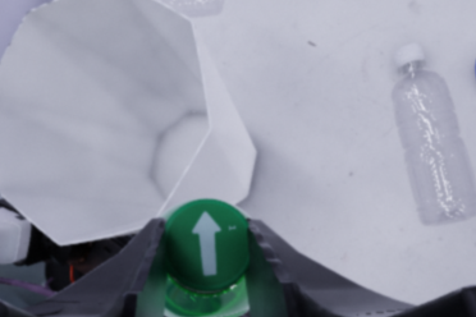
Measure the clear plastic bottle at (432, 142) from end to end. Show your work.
Physical size ~ 19.8 cm
Opposite edges: (411, 57), (453, 223)
Size in pixels = sqrt((453 - 411)**2 + (223 - 57)**2) = 171 px
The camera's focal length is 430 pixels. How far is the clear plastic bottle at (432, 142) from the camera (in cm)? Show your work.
Distance from the camera = focal length * physical size / size in pixels = 430 * 19.8 / 171 = 49.8 cm
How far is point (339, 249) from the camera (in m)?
0.562
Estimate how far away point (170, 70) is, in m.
0.507
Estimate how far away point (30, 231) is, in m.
0.512
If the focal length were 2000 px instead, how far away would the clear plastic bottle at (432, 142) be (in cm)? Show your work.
Distance from the camera = focal length * physical size / size in pixels = 2000 * 19.8 / 171 = 231.6 cm
